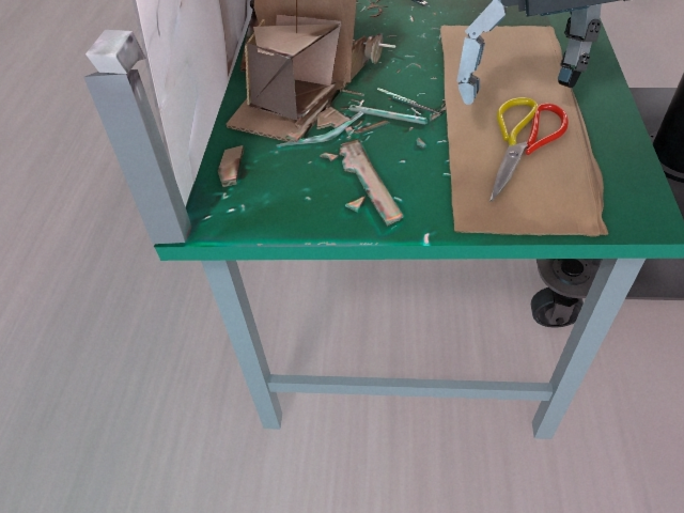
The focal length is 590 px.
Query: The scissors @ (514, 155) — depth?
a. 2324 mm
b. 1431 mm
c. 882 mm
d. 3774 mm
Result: c. 882 mm
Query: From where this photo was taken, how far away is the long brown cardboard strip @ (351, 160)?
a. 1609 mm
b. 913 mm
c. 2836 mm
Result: b. 913 mm
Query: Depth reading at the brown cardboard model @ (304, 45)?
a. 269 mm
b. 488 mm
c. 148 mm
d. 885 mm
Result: d. 885 mm
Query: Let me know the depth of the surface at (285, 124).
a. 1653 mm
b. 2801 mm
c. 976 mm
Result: c. 976 mm
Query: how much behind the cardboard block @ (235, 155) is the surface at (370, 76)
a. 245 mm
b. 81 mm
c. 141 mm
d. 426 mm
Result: c. 141 mm
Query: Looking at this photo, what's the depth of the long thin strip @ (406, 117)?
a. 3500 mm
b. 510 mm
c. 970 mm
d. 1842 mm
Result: c. 970 mm
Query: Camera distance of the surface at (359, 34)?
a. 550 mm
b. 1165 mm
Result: b. 1165 mm
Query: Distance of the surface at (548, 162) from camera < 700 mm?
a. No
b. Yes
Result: a. No
